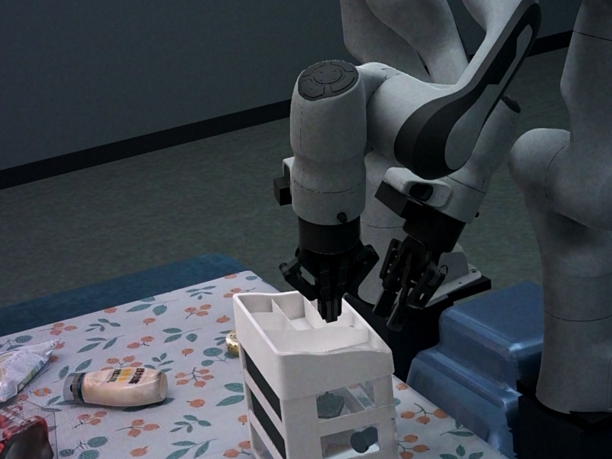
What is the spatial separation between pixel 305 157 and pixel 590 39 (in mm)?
484

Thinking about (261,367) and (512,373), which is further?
(512,373)

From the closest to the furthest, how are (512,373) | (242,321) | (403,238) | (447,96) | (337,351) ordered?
(447,96)
(337,351)
(242,321)
(512,373)
(403,238)

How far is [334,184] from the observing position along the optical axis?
1536mm

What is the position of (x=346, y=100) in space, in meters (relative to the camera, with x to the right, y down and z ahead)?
(0.045, -0.143, 1.483)

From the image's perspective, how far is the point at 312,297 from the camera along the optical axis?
1657 millimetres

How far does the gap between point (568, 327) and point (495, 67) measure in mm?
496

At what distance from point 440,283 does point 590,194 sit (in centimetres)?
22.8

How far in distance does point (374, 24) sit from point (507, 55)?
24.90 inches

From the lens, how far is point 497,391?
6.935 ft

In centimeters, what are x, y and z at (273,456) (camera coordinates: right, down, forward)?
(-4.4, 30.3, 178.9)

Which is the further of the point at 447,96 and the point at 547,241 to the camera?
the point at 547,241

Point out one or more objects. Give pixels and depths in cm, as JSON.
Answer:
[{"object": "cream mayonnaise bottle", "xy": [104, 382], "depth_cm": 208.2}]

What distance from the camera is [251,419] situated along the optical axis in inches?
73.95

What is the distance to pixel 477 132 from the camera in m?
1.53

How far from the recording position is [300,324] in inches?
73.00

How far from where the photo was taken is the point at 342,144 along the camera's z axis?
1506 mm

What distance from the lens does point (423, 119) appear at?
149.6cm
